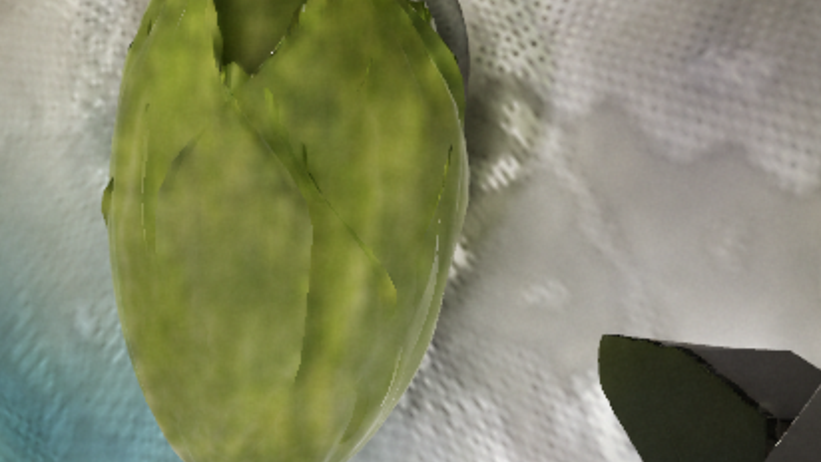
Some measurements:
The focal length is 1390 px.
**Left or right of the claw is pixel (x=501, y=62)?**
Right

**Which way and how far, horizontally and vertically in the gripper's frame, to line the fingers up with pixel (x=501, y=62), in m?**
Right by 0.050 metres / up by 0.036 metres

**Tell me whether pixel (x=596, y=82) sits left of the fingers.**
No

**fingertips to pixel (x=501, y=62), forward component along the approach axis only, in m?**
Roughly 0.096 metres

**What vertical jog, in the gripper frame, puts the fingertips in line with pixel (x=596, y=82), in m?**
Up by 0.032 metres

